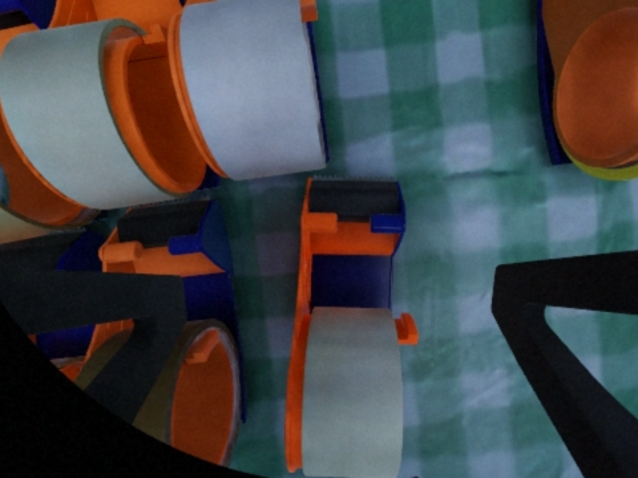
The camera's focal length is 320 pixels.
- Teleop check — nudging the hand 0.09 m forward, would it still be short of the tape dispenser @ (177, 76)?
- no
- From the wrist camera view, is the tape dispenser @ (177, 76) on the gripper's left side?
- yes
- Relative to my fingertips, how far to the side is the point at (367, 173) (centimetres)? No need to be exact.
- 2 cm right
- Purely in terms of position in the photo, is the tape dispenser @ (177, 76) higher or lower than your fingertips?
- higher
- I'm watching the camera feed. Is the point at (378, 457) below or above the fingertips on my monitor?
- below
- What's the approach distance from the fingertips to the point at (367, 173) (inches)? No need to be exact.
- around 5 in
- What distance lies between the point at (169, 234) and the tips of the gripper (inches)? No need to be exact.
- around 5 in
